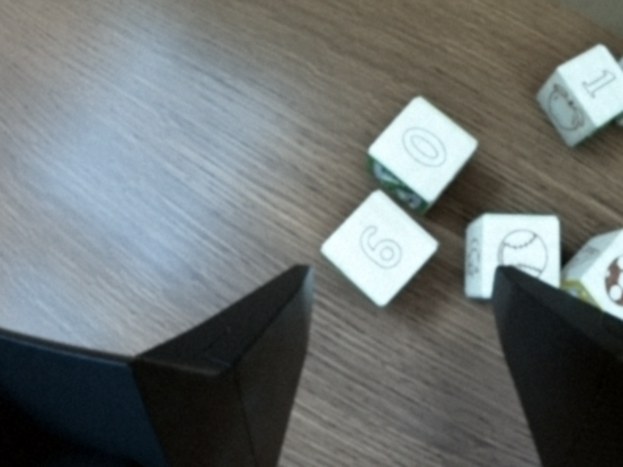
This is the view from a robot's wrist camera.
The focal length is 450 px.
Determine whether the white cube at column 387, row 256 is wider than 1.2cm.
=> Yep
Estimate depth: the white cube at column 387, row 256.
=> 15.1cm
